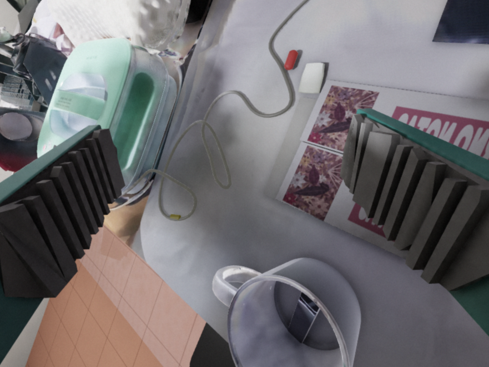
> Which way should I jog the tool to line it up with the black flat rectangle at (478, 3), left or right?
right
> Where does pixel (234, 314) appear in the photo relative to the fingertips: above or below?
below
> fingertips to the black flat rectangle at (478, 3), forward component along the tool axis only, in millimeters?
188 mm
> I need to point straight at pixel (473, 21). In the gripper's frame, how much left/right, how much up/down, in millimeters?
229 mm right and 45 mm up
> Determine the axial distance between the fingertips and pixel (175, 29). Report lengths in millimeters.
339 mm
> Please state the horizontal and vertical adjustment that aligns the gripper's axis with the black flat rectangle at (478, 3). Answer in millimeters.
234 mm right and 60 mm up
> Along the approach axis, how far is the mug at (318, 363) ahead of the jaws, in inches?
1.0 in
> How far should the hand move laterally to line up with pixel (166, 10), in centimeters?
7.7 cm left
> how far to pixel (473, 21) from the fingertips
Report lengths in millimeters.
295 mm
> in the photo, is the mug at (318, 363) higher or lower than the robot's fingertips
lower
